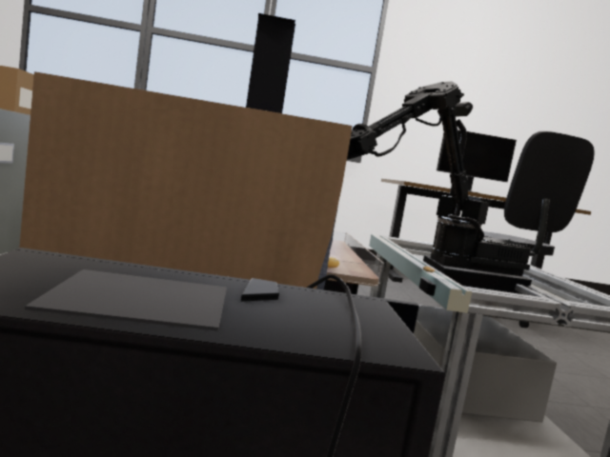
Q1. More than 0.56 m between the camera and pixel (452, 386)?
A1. yes

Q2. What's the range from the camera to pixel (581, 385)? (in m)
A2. 1.880 m

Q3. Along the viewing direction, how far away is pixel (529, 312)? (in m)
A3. 0.845 m

